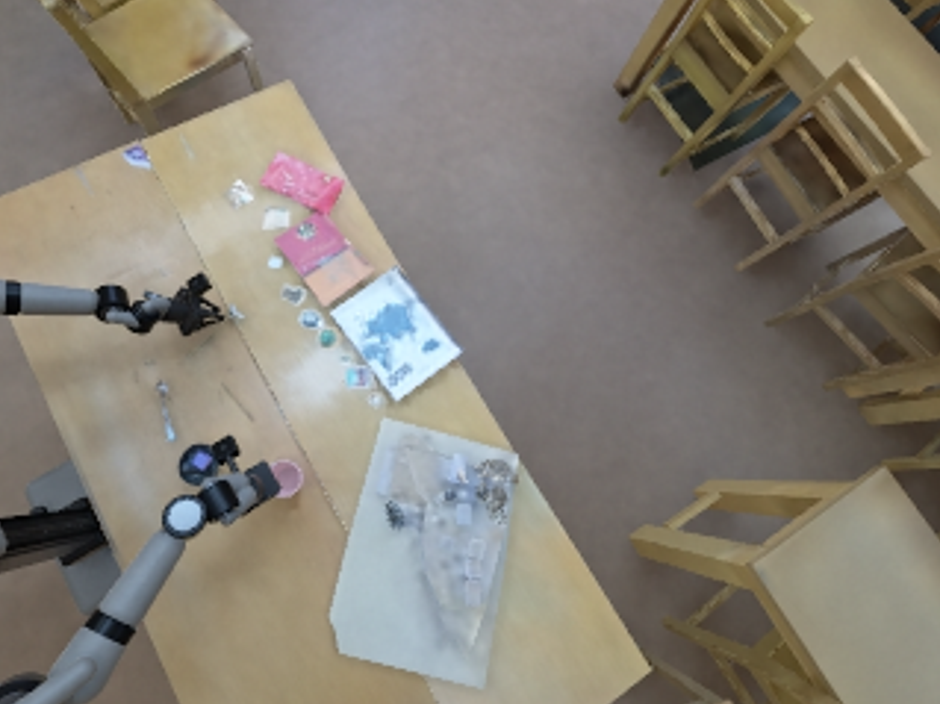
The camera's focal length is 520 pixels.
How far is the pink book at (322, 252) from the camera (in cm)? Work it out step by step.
Physical size ≈ 22.5 cm
Edges: (300, 222), (350, 290)
Size in the image = √((350 - 300)² + (290 - 222)²) = 84 px
Distance from the camera = focal length × physical size / size in the image = 520 × 22.5 / 84 = 139.3 cm
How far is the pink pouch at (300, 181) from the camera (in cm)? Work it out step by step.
Physical size ≈ 20.7 cm
Edges: (268, 165), (336, 200)
Size in the image = √((336 - 268)² + (200 - 165)²) = 76 px
Distance from the camera = focal length × physical size / size in the image = 520 × 20.7 / 76 = 141.6 cm
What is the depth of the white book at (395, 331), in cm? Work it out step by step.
Physical size ≈ 27.7 cm
Edges: (364, 288), (429, 376)
Size in the image = √((429 - 364)² + (376 - 288)²) = 109 px
Distance from the camera = focal length × physical size / size in the image = 520 × 27.7 / 109 = 132.1 cm
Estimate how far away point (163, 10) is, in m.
1.864
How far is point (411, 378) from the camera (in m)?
1.266
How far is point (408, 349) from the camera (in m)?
1.289
